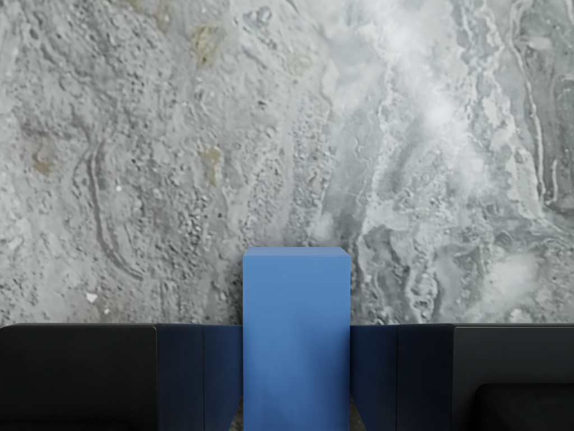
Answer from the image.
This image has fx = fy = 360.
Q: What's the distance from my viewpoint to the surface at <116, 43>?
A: 5.0 inches
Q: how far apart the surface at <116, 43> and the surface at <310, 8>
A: 2.8 inches
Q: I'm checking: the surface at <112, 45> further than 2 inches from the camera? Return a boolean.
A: true
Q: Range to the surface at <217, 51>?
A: 5.0 inches
